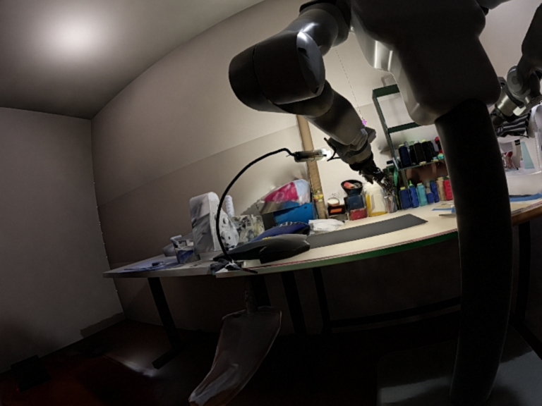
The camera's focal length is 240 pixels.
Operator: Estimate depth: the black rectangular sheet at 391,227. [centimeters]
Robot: 75.3
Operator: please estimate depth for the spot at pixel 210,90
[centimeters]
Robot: 160.3
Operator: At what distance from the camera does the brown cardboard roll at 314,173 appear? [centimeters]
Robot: 130.8
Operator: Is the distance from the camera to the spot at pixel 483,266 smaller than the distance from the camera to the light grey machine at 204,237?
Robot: Yes.
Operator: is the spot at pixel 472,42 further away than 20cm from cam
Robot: Yes.
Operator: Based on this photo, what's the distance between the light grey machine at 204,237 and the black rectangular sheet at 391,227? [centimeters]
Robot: 76.0
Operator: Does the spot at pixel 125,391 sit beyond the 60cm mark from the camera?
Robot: Yes.
